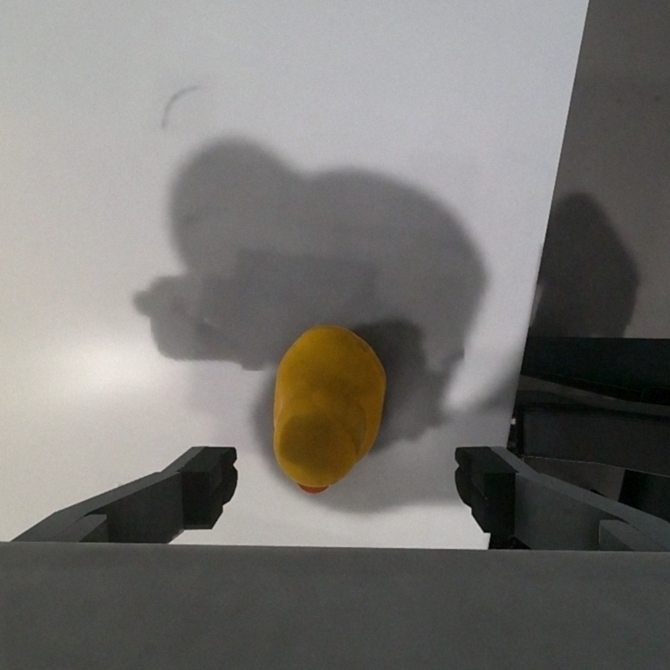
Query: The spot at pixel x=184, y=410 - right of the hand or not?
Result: no
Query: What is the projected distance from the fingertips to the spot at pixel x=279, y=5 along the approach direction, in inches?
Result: 3.7 in
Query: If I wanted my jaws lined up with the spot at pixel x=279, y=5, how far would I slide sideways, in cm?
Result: 4.6 cm to the left
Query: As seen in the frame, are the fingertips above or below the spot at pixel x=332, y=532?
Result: above
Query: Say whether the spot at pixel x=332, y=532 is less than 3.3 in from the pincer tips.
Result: no
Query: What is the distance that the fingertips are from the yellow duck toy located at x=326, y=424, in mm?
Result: 19 mm
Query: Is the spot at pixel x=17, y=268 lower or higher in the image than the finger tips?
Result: higher
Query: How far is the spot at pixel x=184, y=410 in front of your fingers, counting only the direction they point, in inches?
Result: 3.3 in
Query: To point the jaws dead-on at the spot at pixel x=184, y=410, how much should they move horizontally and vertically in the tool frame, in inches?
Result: 4.7 in to the left / 0.5 in down
